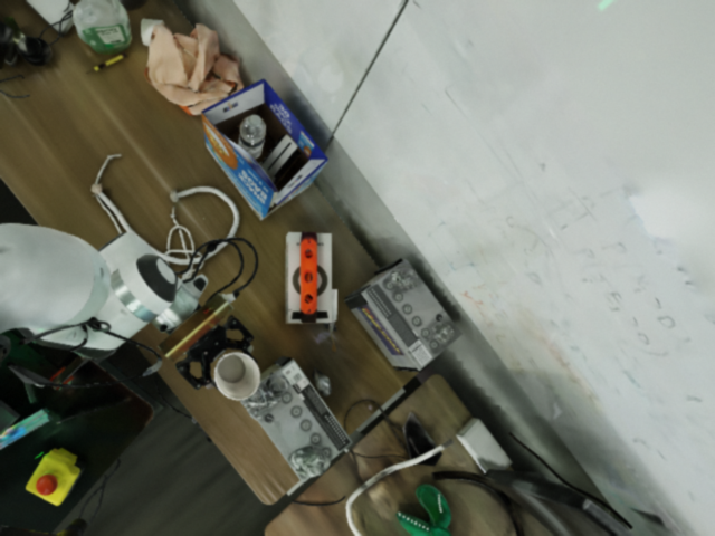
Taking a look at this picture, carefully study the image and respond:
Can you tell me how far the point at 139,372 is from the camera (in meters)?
1.84

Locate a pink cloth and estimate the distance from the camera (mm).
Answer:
(206, 68), 1333 mm

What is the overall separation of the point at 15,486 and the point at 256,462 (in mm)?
508

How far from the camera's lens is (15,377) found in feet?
3.40

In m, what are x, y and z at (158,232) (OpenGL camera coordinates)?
(-0.497, 0.088, -1.342)

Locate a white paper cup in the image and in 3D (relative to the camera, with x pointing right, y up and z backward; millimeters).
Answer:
[235,380], at (-252, -232, -1111)

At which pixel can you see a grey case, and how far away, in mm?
(409,333), 1254 mm

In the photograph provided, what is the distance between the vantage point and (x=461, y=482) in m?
1.44

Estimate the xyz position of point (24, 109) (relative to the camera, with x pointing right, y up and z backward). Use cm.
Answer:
(-80.7, 38.2, -130.3)

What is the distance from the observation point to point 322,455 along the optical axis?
1158 millimetres

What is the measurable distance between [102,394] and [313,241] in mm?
584

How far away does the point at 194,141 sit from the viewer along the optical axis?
54.91 inches

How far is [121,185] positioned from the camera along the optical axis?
4.380ft

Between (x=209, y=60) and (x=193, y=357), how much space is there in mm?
777

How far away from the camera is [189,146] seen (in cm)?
138.9

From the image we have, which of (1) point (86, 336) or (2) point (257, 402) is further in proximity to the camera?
(2) point (257, 402)

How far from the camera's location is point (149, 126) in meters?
1.37

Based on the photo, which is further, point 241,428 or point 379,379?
point 379,379

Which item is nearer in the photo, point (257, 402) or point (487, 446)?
point (257, 402)

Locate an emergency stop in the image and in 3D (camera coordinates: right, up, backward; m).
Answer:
(46, 479), at (-0.542, -0.369, -0.939)

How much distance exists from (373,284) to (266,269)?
1.025ft
